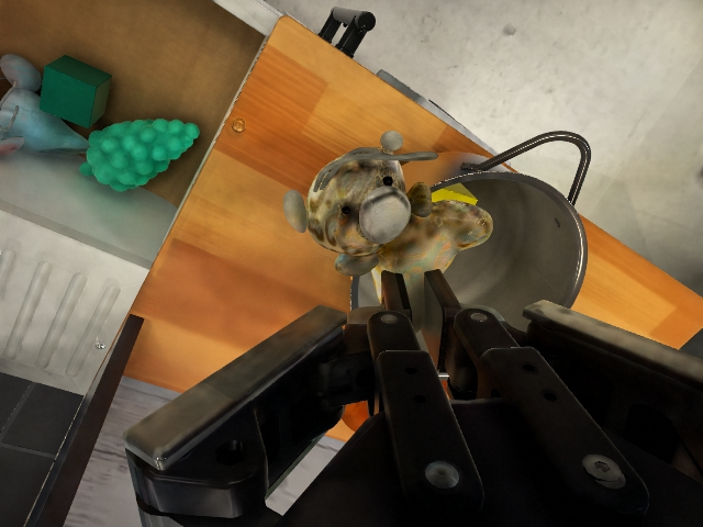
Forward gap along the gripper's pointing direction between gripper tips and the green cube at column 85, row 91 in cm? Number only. 16
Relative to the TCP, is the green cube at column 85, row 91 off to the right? No.
